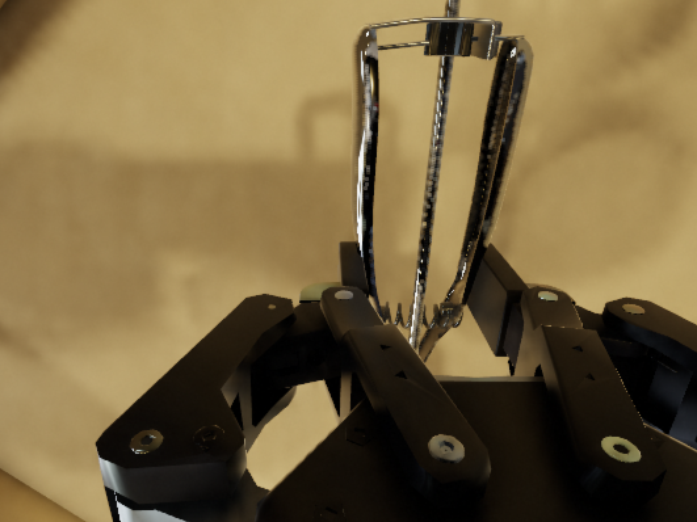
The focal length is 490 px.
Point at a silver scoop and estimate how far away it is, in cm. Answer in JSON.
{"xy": [496, 133], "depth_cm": 14.5}
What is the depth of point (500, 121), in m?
0.143
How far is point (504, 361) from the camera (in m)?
0.299
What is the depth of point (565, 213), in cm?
25.2
